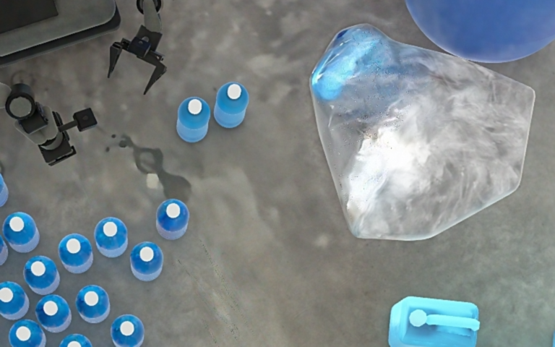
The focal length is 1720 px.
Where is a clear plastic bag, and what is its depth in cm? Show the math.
Pixel: (389, 153)
Endpoints: (315, 113), (517, 187)
Size in pixels = √((517 - 315)² + (187 - 113)²) = 215 px
Real size ≈ 53.0 cm
Distance from the camera = focal length · real size / size in pixels = 1720 · 53.0 / 215 = 424.0 cm
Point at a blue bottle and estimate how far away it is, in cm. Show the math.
Pixel: (114, 246)
Endpoints: (95, 240), (127, 234)
Size in pixels = √((127 - 95)² + (240 - 234)²) = 33 px
Real size ≈ 7.5 cm
Distance from the camera = focal length · real size / size in pixels = 1720 · 7.5 / 33 = 390.9 cm
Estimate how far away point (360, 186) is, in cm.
413.2
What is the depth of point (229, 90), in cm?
401.1
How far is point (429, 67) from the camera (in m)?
4.20
